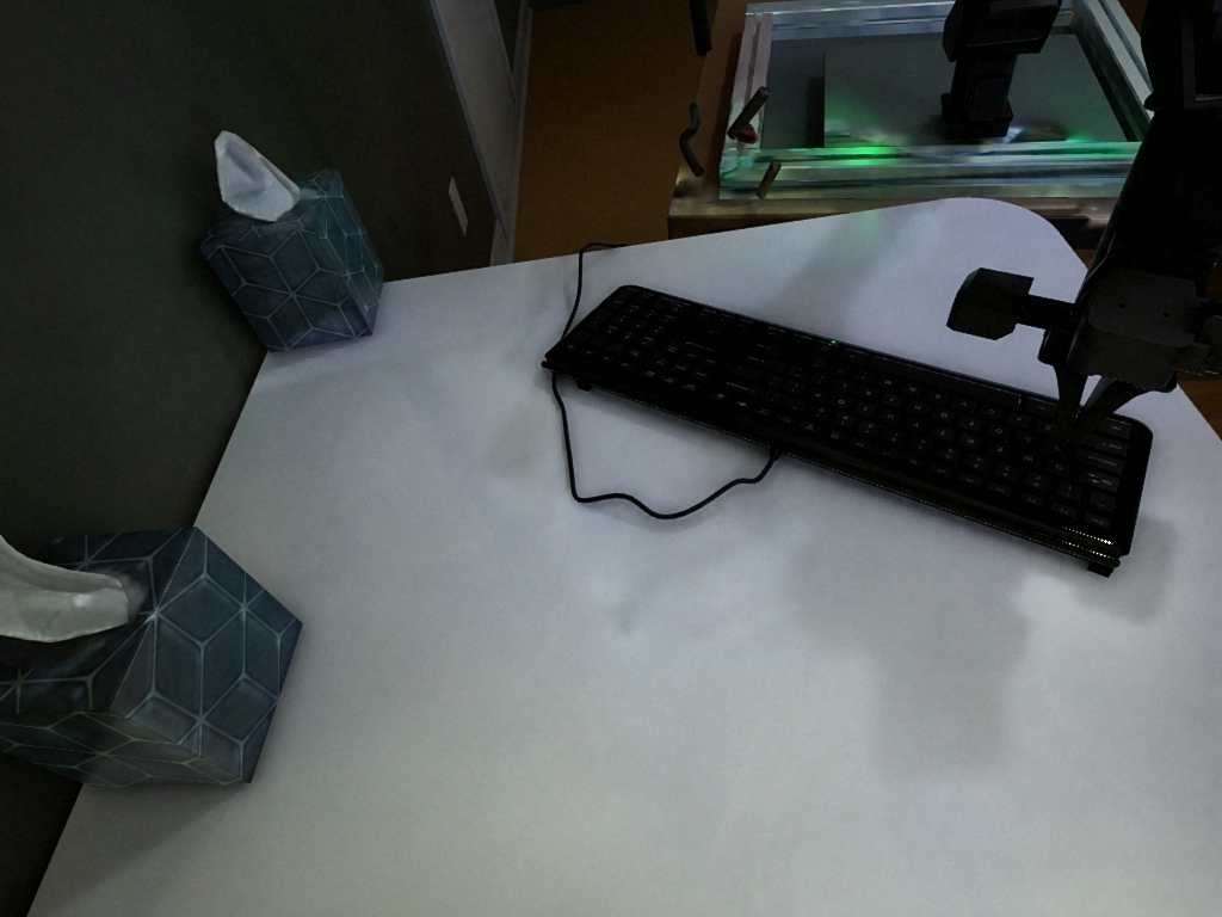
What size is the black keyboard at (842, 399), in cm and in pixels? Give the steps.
True size ≈ 44.3 cm
Edges: (592, 311), (1139, 504)
Size in the image = sqrt((1139 - 592)^2 + (504 - 311)^2) = 580 px
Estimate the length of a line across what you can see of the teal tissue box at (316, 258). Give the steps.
True size ≈ 15.1 cm
Edges: (233, 298), (368, 235)
Size in the image = sqrt((368 - 233)^2 + (298 - 235)^2) = 149 px
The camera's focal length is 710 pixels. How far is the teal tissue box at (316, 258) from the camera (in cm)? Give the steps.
Depth = focal length * true size / size in the image = 710 * 15.1 / 149 = 72.0 cm
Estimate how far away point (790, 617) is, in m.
0.47
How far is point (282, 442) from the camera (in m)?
0.65
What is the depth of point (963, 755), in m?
0.40
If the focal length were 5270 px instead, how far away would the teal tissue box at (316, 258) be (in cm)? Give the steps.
Depth = focal length * true size / size in the image = 5270 * 15.1 / 149 = 534.1 cm
